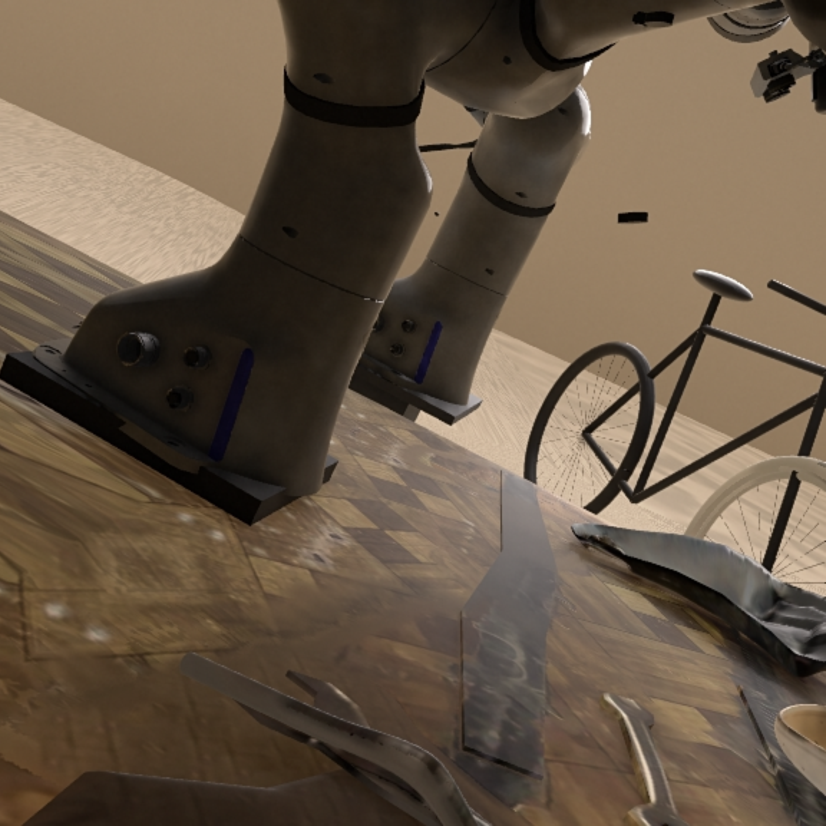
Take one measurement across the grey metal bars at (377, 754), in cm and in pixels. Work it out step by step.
True span ~ 11.4 cm
Edge pixels: (223, 665), (468, 807)
Span in the image = sqrt((468 - 223)**2 + (807 - 665)**2) = 283 px
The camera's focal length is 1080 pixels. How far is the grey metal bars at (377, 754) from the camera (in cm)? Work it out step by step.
Depth = focal length * true span / span in the image = 1080 * 11.4 / 283 = 43.5 cm
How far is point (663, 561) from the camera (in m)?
0.987
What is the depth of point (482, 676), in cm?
60.9
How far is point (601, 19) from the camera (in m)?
0.571
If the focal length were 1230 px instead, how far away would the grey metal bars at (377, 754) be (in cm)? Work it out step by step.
Depth = focal length * true span / span in the image = 1230 * 11.4 / 283 = 49.5 cm
